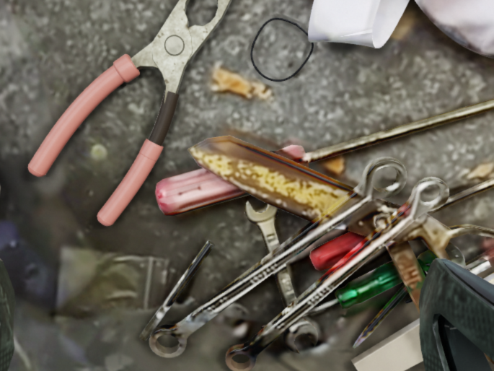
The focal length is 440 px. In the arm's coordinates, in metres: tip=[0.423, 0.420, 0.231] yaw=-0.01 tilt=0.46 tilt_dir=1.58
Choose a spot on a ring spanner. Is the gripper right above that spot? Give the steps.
Ring spanner: pixel (363, 248)
Where the gripper would land: (218, 185)
Offset right in the picture: about 0.100 m
Offset up in the picture: about -0.042 m
Picture right, in the arm's axes = (cos(yaw), sin(yaw)) = (cos(-0.01), sin(-0.01)) = (1.000, -0.010)
Picture up, in the arm's axes = (-sin(yaw), cos(yaw)) = (0.010, 1.000)
Move = offset right * picture right + offset up * picture up = 0.100 * (1.000, -0.010) + (-0.042) * (0.010, 1.000) = (0.100, -0.043) m
New position = tip + move = (0.423, 0.420) + (0.100, -0.043) = (0.523, 0.377) m
Length of the move = sqrt(0.100^2 + (-0.043)^2) = 0.109 m
Lined up (within 0.02 m)? 0.109 >= 0.02, so no
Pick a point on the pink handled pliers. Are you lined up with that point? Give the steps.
Pink handled pliers: pixel (177, 40)
Where the gripper would land: (218, 185)
Offset right in the picture: about -0.029 m
Offset up in the picture: about 0.102 m
Picture right, in the arm's axes = (cos(yaw), sin(yaw)) = (cos(-0.01), sin(-0.01)) = (1.000, -0.010)
Picture up, in the arm's axes = (-sin(yaw), cos(yaw)) = (0.010, 1.000)
Move = offset right * picture right + offset up * picture up = -0.029 * (1.000, -0.010) + 0.102 * (0.010, 1.000) = (-0.028, 0.102) m
New position = tip + move = (0.423, 0.420) + (-0.028, 0.102) = (0.395, 0.522) m
Length of the move = sqrt((-0.028)^2 + 0.102^2) = 0.106 m
Lined up (within 0.02 m)? 0.106 >= 0.02, so no
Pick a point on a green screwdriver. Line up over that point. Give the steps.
Green screwdriver: pixel (377, 276)
Where the gripper would land: (218, 185)
Offset right in the picture: about 0.120 m
Offset up in the picture: about -0.069 m
Picture right, in the arm's axes = (cos(yaw), sin(yaw)) = (cos(-0.01), sin(-0.01)) = (1.000, -0.010)
Picture up, in the arm's axes = (-sin(yaw), cos(yaw)) = (0.010, 1.000)
Move = offset right * picture right + offset up * picture up = 0.120 * (1.000, -0.010) + (-0.069) * (0.010, 1.000) = (0.119, -0.070) m
New position = tip + move = (0.423, 0.420) + (0.119, -0.070) = (0.542, 0.350) m
Length of the move = sqrt(0.119^2 + (-0.070)^2) = 0.138 m
Lined up before moving (within 0.02 m)? 0.138 >= 0.02, so no
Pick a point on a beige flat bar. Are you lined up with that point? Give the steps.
Beige flat bar: pixel (397, 346)
Where the gripper would land: (218, 185)
Offset right in the picture: about 0.141 m
Offset up in the picture: about -0.128 m
Picture right, in the arm's axes = (cos(yaw), sin(yaw)) = (cos(-0.01), sin(-0.01)) = (1.000, -0.010)
Picture up, in the arm's axes = (-sin(yaw), cos(yaw)) = (0.010, 1.000)
Move = offset right * picture right + offset up * picture up = 0.141 * (1.000, -0.010) + (-0.128) * (0.010, 1.000) = (0.140, -0.129) m
New position = tip + move = (0.423, 0.420) + (0.140, -0.129) = (0.563, 0.291) m
Length of the move = sqrt(0.140^2 + (-0.129)^2) = 0.190 m
Lined up (within 0.02 m)? 0.190 >= 0.02, so no
